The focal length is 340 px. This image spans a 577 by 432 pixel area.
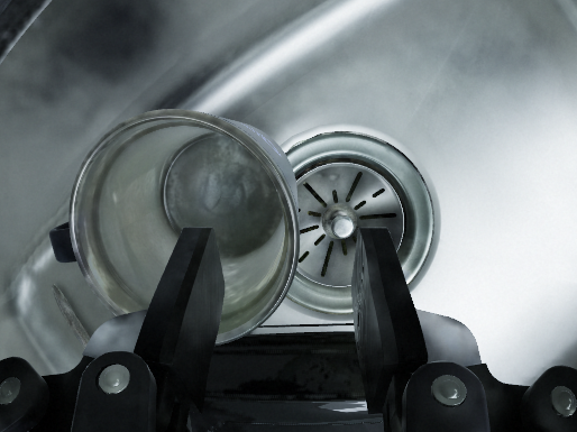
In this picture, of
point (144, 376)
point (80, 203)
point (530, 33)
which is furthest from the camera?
point (530, 33)

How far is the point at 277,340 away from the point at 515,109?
221 millimetres

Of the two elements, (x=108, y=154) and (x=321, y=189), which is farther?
(x=321, y=189)

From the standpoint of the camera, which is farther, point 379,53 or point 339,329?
point 339,329

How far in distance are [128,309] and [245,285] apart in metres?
0.055

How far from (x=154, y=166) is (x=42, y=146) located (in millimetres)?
63

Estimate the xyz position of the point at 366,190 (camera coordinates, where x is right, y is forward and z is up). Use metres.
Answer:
(0.051, 0.219, 0.017)

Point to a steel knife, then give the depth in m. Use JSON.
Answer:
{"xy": [61, 297], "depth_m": 0.234}

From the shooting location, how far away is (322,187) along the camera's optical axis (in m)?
0.221

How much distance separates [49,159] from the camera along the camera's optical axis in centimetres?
15.4

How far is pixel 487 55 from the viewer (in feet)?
0.584

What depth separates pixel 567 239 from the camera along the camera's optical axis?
0.618 feet

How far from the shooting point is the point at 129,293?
0.135m

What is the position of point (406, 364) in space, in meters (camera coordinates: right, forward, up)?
(0.018, 0.048, -0.023)

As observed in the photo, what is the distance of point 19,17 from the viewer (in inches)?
2.61

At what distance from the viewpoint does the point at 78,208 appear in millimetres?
114

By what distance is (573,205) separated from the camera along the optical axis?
0.184 meters
